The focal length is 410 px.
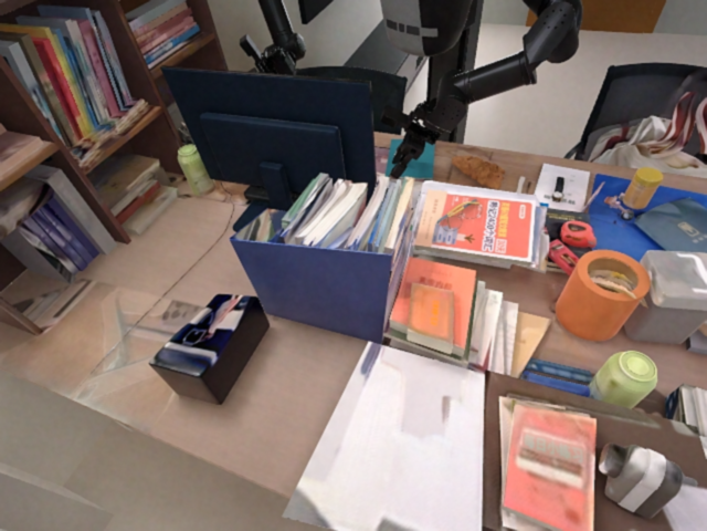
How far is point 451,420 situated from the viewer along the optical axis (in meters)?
0.718

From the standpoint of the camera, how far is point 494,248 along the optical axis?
36.88 inches

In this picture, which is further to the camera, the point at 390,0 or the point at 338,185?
the point at 390,0

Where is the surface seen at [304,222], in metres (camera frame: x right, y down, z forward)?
(-0.101, -0.088, 0.849)

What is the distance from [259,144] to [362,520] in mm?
893

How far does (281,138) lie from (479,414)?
0.789 meters

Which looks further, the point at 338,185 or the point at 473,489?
the point at 338,185

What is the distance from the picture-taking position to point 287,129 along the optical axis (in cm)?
103.2

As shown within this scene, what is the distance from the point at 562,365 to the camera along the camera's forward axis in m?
0.878

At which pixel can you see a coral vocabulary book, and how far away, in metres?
(484,240), 0.952 metres

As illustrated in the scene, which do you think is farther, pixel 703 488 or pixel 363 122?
pixel 363 122

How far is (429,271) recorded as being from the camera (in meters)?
0.896

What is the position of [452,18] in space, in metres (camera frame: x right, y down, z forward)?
(0.282, -0.705, 1.174)

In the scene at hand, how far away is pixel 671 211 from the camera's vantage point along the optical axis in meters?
1.139

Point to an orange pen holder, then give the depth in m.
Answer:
(599, 313), 0.845 m

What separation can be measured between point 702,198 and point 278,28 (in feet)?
4.478

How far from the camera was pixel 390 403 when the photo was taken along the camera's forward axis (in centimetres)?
74.3

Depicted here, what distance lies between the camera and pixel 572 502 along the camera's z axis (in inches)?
23.32

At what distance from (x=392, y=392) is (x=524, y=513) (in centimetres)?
27.0
